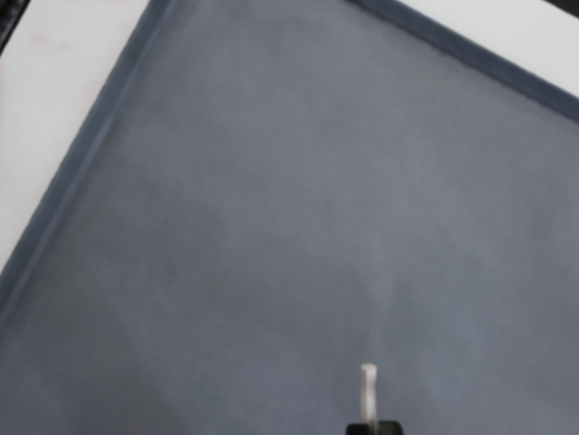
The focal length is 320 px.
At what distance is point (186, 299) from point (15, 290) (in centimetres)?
15.5

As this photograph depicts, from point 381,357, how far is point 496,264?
6.08 inches

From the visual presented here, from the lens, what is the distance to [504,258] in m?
0.312

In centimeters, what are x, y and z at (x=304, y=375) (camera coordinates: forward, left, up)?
(31.8, -1.8, -15.6)

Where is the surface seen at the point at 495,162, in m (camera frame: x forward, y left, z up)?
(0.312, -0.220, 0.059)

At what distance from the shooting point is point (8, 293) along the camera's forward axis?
0.324 metres

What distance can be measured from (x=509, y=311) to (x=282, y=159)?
28.5cm

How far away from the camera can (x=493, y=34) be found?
31.4cm

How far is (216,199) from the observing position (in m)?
0.323

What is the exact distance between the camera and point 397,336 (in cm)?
31.6

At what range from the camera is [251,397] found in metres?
0.320

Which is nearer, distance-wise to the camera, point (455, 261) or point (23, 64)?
point (455, 261)

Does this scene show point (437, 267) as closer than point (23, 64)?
Yes

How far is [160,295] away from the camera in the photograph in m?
0.325

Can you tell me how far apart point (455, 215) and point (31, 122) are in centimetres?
43.5

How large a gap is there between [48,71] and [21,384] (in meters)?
0.301

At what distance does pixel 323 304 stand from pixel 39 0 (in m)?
0.414

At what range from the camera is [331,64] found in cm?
32.1

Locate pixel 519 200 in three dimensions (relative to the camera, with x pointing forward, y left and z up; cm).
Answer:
(31.1, -24.6, 1.8)

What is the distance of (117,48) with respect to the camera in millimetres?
335
